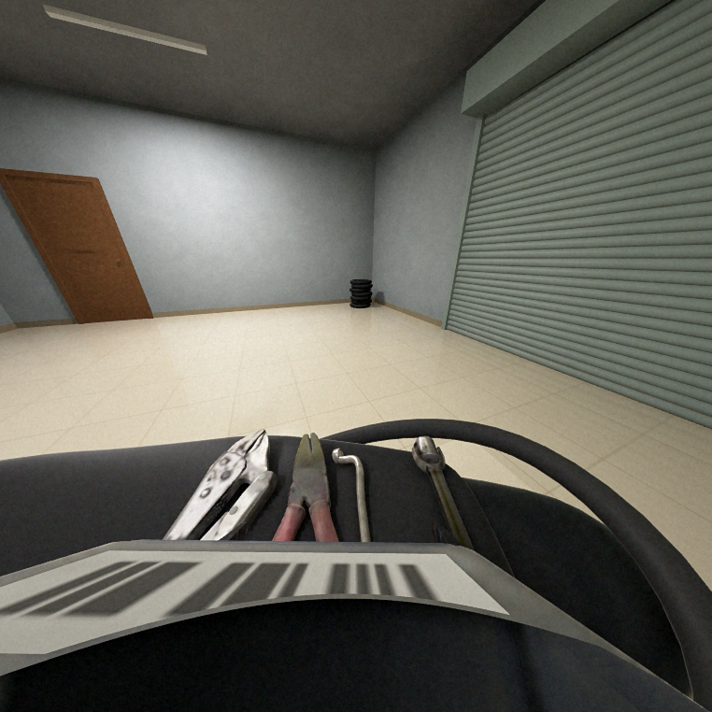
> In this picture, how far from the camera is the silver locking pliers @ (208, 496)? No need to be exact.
Approx. 7 inches
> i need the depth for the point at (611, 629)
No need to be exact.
Approx. 5 inches
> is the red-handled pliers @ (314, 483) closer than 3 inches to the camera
No
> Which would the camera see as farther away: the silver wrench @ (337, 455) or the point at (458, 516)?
The silver wrench @ (337, 455)
